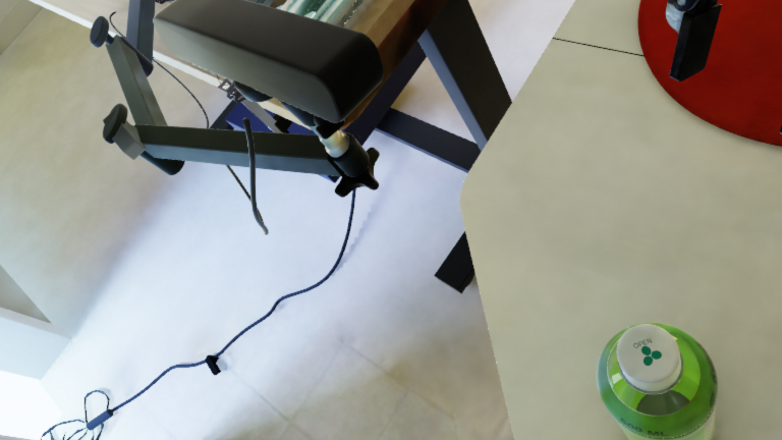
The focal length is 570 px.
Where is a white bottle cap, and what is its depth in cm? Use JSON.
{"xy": [655, 360], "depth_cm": 28.3}
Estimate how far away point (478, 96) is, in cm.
107.9
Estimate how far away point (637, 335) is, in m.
0.291
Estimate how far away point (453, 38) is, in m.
0.961
